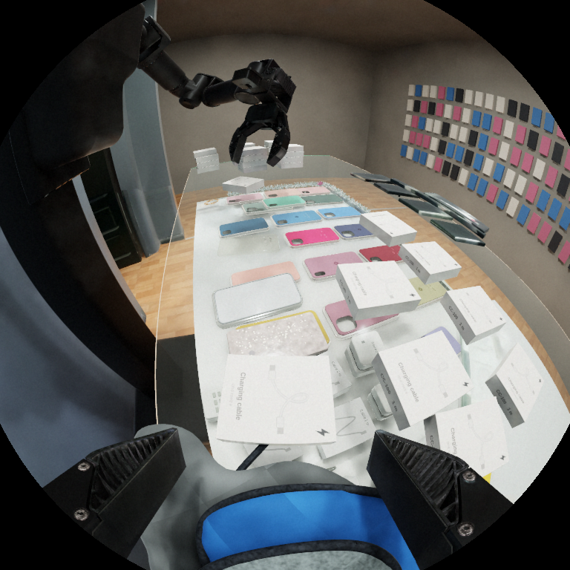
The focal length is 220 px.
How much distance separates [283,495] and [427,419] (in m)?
0.124

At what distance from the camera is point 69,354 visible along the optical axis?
50.1 centimetres

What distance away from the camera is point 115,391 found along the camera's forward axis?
2.395ft

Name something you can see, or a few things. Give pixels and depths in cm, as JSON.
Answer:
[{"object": "white cable box", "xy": [267, 384], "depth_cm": 14.5}]

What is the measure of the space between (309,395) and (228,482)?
82mm

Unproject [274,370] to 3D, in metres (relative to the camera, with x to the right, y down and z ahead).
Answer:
(-0.007, 0.064, 0.154)

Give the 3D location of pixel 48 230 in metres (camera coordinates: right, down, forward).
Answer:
(-0.465, -0.107, 0.236)

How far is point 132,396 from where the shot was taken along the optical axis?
2.832 feet

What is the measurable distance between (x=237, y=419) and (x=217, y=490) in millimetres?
53

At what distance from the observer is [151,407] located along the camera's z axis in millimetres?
758

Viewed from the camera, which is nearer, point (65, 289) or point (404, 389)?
point (404, 389)

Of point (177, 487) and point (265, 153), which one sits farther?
point (265, 153)

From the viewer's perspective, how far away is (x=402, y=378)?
0.143m

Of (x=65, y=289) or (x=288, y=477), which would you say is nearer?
(x=288, y=477)

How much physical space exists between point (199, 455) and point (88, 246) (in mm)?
545

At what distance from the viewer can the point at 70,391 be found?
0.436m

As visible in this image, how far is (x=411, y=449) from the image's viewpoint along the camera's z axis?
0.207 feet

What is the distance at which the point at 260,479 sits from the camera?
3.83 inches
